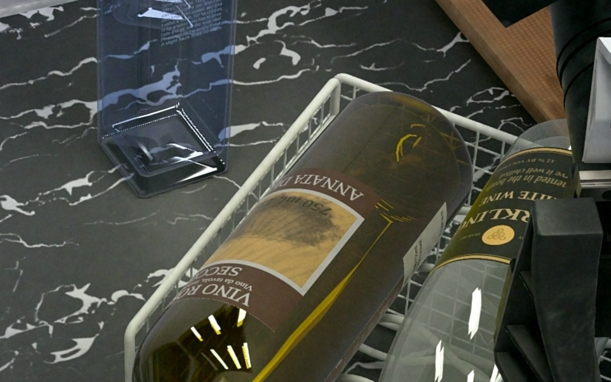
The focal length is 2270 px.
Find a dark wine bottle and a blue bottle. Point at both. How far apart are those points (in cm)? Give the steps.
Dark wine bottle: pixel (294, 319), depth ~ 92.4 cm
Blue bottle: pixel (144, 104), depth ~ 119.0 cm
Difference across the image ~ 12.6 cm
Depth difference = 119.0 - 92.4 = 26.6 cm
Total distance = sqrt(difference across the image**2 + depth difference**2) = sqrt(12.6**2 + 26.6**2) = 29.4 cm
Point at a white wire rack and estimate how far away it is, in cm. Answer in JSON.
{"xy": [165, 289], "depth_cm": 97.0}
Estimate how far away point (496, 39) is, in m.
1.34
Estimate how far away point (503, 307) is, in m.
0.76
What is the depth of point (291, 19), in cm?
136.3
